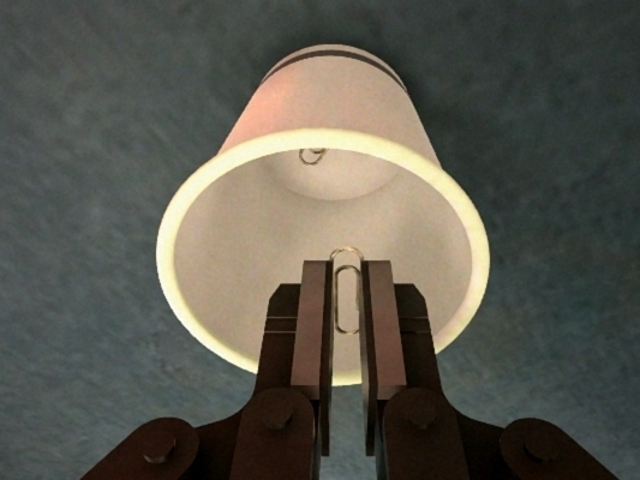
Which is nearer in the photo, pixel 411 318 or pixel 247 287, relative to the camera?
pixel 411 318

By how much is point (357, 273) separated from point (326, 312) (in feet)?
0.065

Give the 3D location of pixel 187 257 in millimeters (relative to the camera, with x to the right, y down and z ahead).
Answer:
(-33, 4, 150)

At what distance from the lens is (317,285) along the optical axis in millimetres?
123

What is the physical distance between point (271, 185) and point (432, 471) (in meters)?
0.137

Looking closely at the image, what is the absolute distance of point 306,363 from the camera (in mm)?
107

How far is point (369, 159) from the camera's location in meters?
0.206

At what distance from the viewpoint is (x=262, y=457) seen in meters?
0.091

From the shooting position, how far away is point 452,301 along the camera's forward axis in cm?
15.0

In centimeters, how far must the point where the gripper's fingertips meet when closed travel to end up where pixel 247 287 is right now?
4.9

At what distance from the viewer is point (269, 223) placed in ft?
0.645

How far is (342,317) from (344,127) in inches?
2.71

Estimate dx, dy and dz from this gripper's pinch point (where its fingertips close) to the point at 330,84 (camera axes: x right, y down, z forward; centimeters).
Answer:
(-0.3, -5.6, 1.8)

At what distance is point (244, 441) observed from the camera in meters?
0.093

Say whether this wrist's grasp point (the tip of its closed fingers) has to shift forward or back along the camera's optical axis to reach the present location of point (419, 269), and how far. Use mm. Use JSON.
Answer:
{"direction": "forward", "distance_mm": 38}

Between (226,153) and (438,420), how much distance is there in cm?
6.5

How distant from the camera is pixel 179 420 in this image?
0.317 feet

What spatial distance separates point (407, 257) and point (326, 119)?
0.211 feet

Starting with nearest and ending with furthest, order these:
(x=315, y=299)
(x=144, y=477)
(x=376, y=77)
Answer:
(x=144, y=477), (x=315, y=299), (x=376, y=77)

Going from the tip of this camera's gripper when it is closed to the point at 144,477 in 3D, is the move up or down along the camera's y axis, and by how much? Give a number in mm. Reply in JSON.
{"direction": "down", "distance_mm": 20}

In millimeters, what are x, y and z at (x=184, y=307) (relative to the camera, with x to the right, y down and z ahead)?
(-33, 17, 145)

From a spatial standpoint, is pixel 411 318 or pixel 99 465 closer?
pixel 99 465

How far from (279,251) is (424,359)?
88 mm

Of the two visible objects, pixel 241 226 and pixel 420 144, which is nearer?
pixel 420 144

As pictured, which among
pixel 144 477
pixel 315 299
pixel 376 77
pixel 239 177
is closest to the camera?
pixel 144 477

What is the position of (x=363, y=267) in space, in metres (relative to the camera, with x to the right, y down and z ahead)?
(0.009, 0.006, 0.128)

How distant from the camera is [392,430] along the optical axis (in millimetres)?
94
